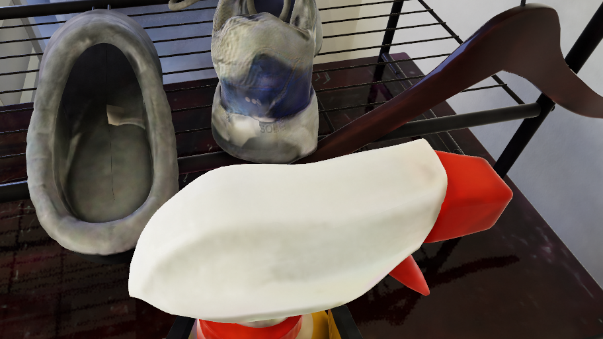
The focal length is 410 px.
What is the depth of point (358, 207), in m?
0.095
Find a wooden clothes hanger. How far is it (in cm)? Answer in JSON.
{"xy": [520, 53], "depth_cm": 29.7}
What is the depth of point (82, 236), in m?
0.242
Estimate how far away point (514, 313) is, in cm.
40.4
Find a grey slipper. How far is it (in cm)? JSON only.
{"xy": [96, 138], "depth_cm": 30.8}
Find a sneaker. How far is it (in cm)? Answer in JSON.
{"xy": [260, 8], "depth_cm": 35.6}
